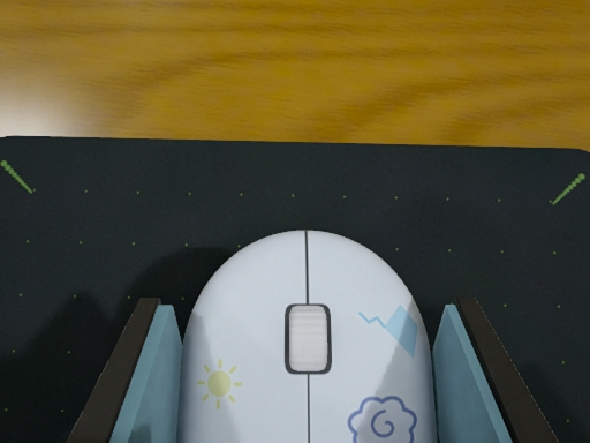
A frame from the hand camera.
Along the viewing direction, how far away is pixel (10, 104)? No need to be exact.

It's 0.17 metres away.

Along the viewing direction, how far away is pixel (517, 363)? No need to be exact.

It's 0.15 metres away.

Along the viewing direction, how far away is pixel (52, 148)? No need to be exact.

It's 0.17 metres away.

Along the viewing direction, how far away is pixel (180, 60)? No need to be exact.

It's 0.18 metres away.

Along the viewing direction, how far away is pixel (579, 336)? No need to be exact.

It's 0.16 metres away.

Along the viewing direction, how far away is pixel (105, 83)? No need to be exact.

It's 0.17 metres away.

